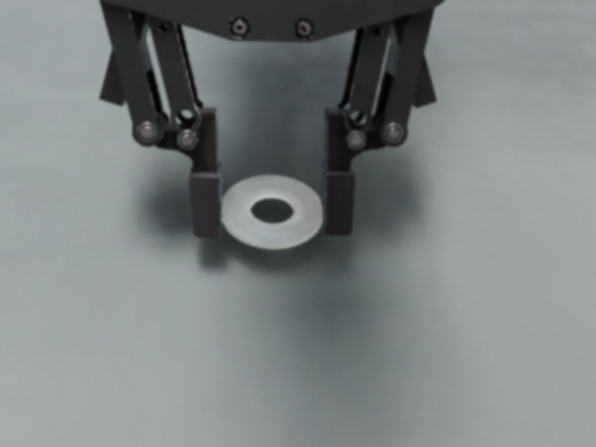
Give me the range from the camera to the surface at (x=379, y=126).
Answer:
21.2 centimetres.
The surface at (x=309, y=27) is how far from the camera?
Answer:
19.9 centimetres.
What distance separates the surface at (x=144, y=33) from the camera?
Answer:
20.9 centimetres.
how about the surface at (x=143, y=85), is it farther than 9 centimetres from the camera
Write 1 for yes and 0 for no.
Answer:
1
